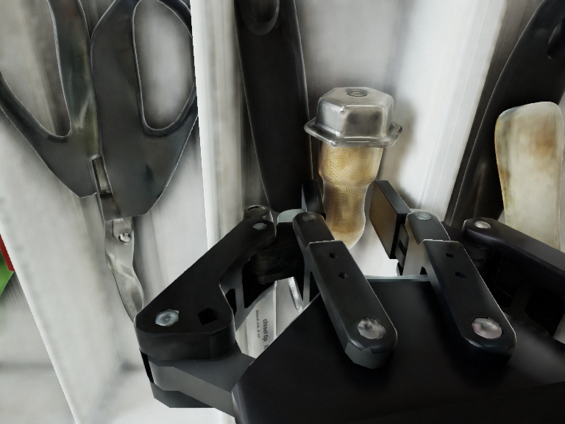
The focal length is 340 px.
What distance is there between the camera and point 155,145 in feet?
0.536

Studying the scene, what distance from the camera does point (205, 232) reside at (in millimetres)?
202

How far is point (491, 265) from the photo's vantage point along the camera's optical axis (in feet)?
0.412

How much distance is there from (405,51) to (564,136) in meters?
0.102

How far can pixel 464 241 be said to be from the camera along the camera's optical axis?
120mm

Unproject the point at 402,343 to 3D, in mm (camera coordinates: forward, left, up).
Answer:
(76, -27, -30)

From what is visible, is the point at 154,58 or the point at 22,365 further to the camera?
the point at 22,365

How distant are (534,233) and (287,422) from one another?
158mm

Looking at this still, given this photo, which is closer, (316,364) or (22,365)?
(316,364)

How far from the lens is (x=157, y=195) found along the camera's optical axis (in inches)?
7.03

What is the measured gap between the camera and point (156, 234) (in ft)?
0.662

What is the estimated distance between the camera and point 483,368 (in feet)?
0.231

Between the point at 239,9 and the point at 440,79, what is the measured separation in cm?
8.5

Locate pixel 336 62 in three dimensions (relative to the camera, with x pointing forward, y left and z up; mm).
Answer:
(160, -26, 71)

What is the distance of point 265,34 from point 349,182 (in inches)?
2.82

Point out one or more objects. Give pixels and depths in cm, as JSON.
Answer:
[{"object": "scissors", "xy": [94, 68], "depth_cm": 13.7}, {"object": "black handled utensil", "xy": [268, 111], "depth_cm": 15.1}, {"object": "wooden turner", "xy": [538, 186], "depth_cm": 15.3}]

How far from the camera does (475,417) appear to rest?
41 mm
